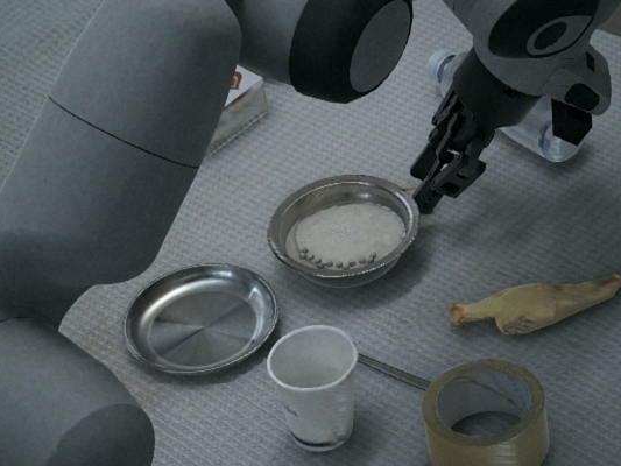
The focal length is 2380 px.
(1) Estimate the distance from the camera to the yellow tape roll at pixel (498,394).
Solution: The camera is 197cm from the yellow tape roll at pixel (498,394).
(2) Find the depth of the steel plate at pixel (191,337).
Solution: About 211cm.
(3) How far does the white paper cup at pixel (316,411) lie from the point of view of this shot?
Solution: Around 194cm.
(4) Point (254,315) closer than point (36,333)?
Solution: no
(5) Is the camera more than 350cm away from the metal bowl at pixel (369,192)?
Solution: no
